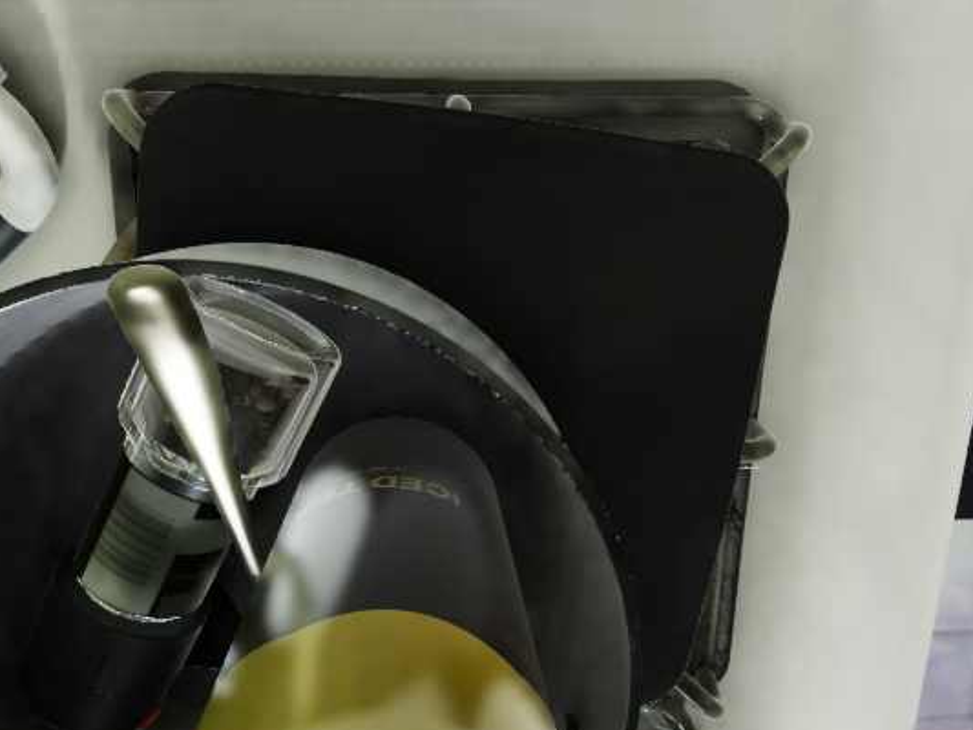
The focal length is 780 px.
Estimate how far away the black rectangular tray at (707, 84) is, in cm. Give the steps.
Actual span ~ 19.3 cm
Edges: (129, 81), (740, 87)
Span in the image = sqrt((740 - 129)**2 + (87 - 81)**2) = 611 px
Depth = focal length * actual span / span in the image = 780 * 19.3 / 611 = 24.6 cm
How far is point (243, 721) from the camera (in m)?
0.095
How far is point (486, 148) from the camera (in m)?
0.201
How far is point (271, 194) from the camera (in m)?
0.206
